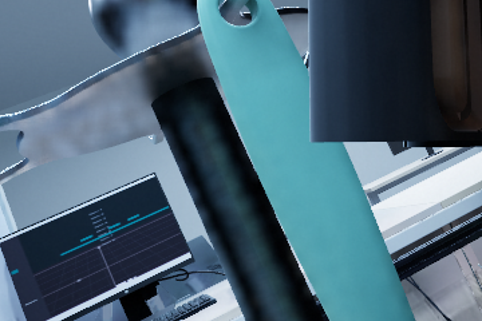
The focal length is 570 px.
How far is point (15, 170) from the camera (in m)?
0.155
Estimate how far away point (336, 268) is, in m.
0.098
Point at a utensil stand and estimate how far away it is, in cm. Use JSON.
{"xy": [159, 56], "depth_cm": 11.7}
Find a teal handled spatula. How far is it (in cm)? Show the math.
Position in the image: (247, 74)
Edge pixels: (290, 242), (370, 207)
Span in the image = √((370 - 290)² + (242 - 207)²) = 87 px
Actual span ≈ 1.6 cm
Depth = focal length · actual span / span in the image = 570 · 1.6 / 87 = 10.5 cm
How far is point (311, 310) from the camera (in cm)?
14.2
